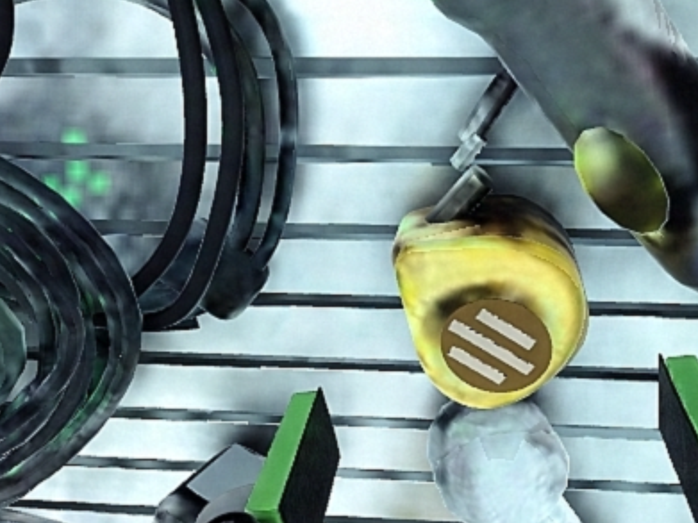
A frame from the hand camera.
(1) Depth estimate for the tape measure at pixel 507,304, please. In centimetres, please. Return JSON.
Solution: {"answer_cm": 18.1}
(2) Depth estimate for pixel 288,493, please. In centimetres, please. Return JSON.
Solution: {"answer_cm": 12.4}
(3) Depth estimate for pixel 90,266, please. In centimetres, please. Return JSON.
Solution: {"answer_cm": 21.4}
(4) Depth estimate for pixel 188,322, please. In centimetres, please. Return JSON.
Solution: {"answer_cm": 26.1}
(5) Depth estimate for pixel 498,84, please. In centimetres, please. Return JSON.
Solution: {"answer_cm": 18.8}
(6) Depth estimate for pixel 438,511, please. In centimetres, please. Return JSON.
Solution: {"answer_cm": 28.5}
